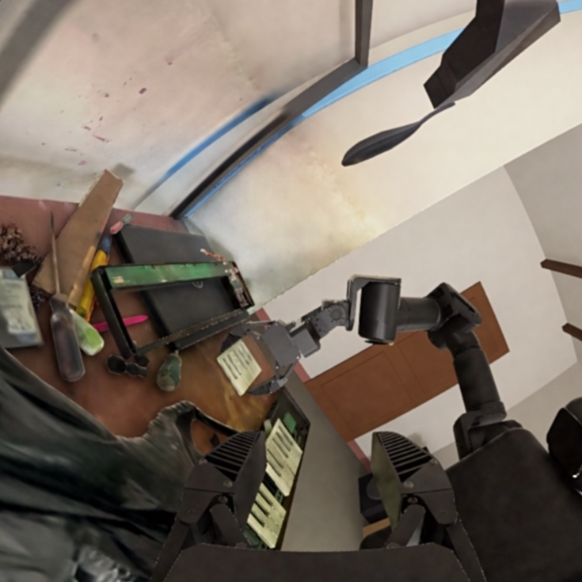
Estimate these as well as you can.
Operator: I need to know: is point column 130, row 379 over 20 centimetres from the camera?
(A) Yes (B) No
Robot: (A)
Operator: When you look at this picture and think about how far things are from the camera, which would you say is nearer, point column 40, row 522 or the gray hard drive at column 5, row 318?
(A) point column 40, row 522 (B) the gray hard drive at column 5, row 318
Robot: (A)
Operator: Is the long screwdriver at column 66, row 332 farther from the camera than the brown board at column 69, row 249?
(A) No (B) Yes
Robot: (A)
